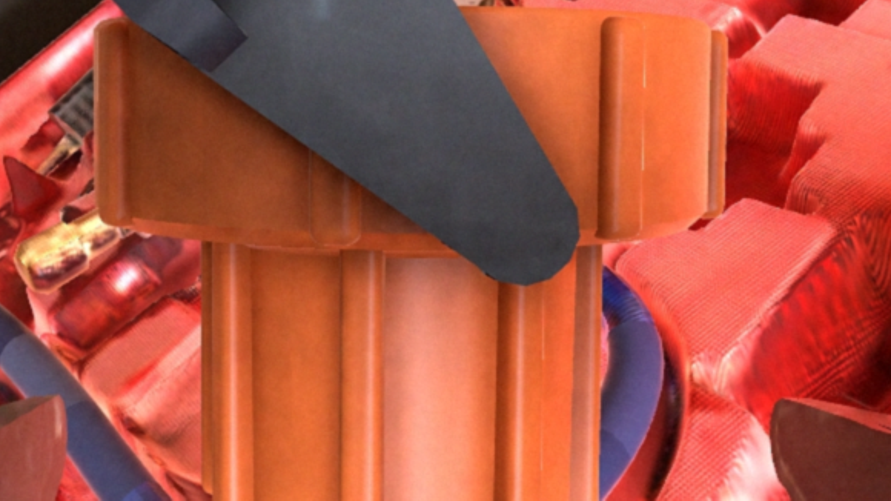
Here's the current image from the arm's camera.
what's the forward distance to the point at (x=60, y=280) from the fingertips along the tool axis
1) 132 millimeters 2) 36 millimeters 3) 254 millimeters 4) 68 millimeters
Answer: 3)
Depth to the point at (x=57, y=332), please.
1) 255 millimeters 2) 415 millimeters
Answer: 2)
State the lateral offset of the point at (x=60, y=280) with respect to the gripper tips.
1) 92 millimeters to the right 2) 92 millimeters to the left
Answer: 2)
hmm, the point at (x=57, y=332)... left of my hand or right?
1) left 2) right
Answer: 1)
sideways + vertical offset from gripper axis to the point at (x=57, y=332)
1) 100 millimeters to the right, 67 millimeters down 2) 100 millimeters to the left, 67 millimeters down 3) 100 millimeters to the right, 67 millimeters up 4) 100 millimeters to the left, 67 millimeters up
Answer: 2)
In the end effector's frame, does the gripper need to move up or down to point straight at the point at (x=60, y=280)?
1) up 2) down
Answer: 2)
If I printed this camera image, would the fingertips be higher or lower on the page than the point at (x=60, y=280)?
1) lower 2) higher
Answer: 1)
